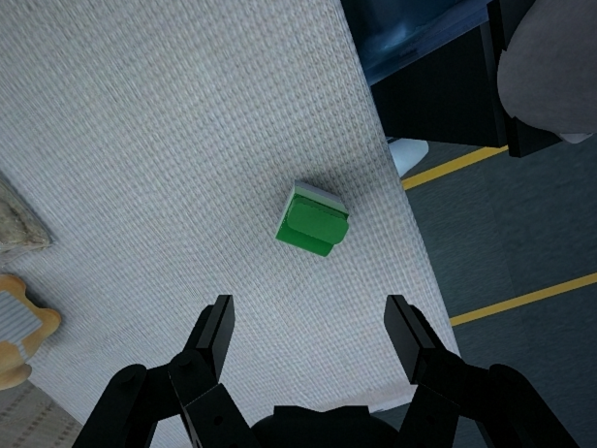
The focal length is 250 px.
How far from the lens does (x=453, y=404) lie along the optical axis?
78 millimetres

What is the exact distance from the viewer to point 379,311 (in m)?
0.41

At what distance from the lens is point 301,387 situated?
1.537 feet

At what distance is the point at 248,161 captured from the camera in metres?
0.32

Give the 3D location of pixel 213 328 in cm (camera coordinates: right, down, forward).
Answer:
(-3.8, 4.7, 11.3)

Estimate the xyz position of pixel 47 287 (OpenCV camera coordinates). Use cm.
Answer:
(-39.0, 9.8, 38.3)

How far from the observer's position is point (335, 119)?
11.85 inches

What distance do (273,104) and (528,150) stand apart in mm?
307

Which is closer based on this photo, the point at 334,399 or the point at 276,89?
the point at 276,89

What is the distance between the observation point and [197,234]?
1.169 ft

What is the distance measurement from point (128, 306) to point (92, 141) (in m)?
0.25

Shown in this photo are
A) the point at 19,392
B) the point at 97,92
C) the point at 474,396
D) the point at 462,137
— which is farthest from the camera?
the point at 19,392

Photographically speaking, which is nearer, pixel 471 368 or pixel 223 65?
pixel 471 368

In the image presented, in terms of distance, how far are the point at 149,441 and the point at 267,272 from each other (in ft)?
0.95

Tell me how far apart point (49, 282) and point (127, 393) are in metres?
0.44

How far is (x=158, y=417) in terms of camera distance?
93 mm

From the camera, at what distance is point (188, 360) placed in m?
0.10
